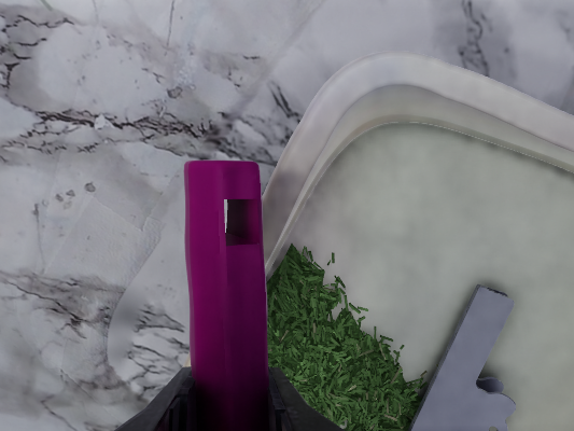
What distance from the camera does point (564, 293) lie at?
0.258 m

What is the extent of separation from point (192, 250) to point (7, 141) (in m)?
0.180

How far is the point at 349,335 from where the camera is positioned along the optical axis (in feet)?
0.858

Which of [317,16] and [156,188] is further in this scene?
[156,188]

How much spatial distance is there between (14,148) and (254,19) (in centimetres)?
14.9

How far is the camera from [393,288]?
255 millimetres

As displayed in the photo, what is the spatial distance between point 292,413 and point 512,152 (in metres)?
0.197

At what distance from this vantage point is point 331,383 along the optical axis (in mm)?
261

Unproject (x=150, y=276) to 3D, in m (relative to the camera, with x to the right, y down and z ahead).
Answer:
(-0.082, 0.036, 0.255)

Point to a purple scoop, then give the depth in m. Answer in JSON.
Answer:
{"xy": [228, 319], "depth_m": 0.111}

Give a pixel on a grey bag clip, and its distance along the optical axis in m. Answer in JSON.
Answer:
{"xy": [456, 412], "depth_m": 0.259}

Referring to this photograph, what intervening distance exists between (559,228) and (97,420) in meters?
0.309

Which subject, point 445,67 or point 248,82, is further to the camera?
point 248,82

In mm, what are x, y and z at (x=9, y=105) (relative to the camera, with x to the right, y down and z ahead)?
(-150, -60, 227)

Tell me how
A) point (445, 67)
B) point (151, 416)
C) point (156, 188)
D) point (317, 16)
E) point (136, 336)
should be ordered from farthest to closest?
point (136, 336) > point (156, 188) > point (317, 16) > point (445, 67) > point (151, 416)

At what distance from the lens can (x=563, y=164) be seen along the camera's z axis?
0.698 feet

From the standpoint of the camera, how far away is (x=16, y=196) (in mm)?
241

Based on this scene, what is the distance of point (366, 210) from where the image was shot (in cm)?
24.2

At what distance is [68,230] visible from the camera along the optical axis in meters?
0.247
